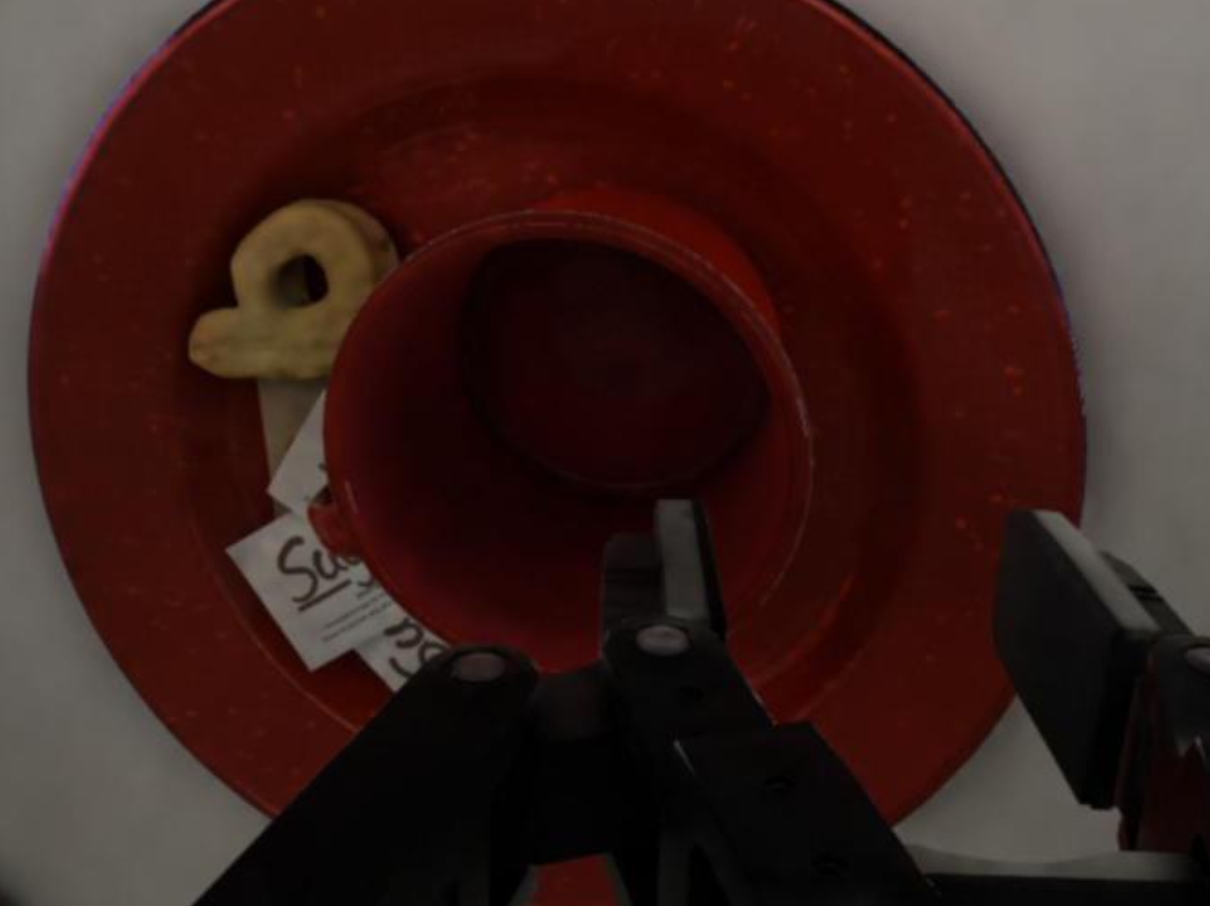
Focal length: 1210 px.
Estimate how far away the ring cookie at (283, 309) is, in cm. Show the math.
Actual size: about 5.1 cm
Endpoints: (241, 377), (351, 203)
Apparent size = sqrt((351 - 241)^2 + (377 - 203)^2) = 206 px
Distance from the camera = focal length * actual size / apparent size = 1210 * 5.1 / 206 = 30.0 cm
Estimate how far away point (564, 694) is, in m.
0.122
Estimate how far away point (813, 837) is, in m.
0.087
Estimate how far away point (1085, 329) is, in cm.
28.3
